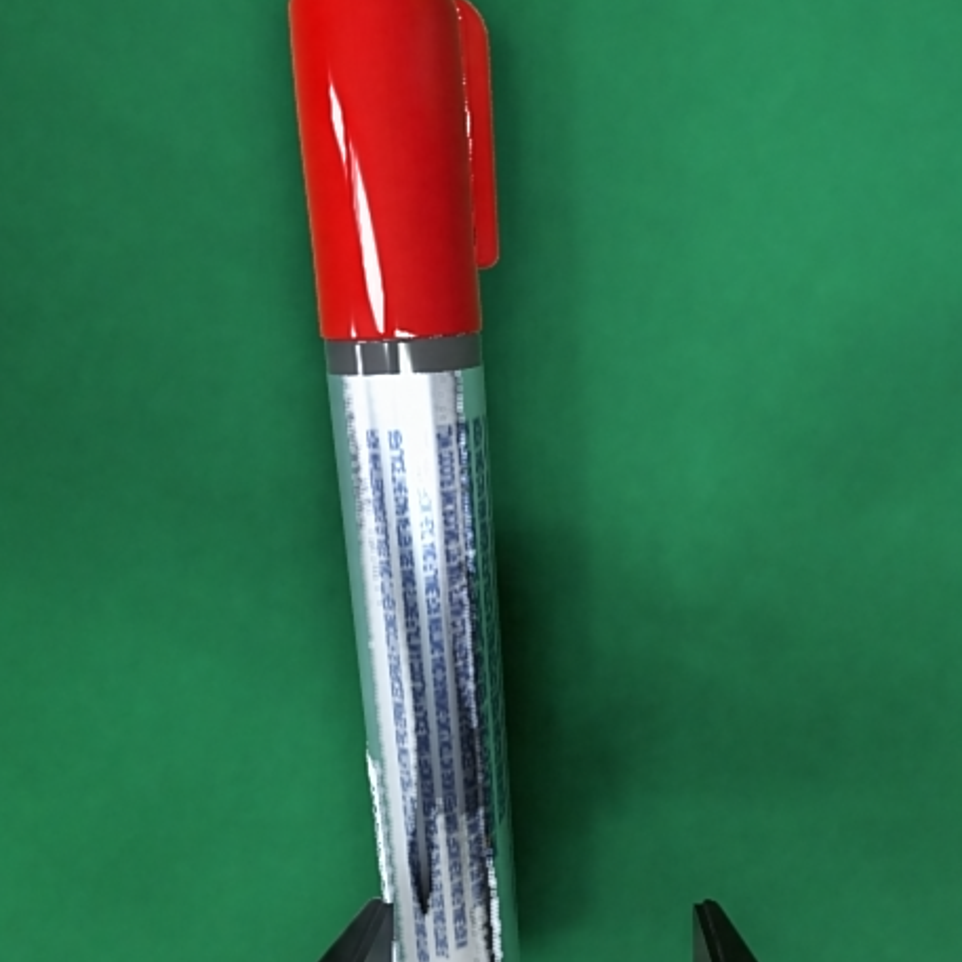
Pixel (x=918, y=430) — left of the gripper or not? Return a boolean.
False

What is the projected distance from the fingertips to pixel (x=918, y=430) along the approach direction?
0.7 centimetres.

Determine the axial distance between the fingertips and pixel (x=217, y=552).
0.6 centimetres.

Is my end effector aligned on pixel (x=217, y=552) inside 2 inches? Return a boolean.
False

